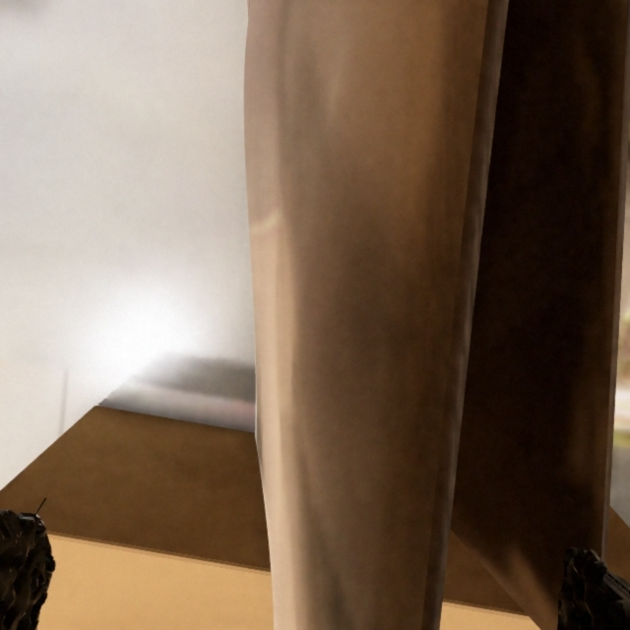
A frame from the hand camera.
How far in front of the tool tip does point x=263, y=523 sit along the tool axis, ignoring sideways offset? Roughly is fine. 6 inches
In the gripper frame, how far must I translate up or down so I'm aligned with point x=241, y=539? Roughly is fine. 5 inches down
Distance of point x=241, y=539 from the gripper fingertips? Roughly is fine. 7 inches
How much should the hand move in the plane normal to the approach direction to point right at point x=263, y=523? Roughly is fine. 1 inch to the left / 5 inches down
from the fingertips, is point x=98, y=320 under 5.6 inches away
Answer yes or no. no
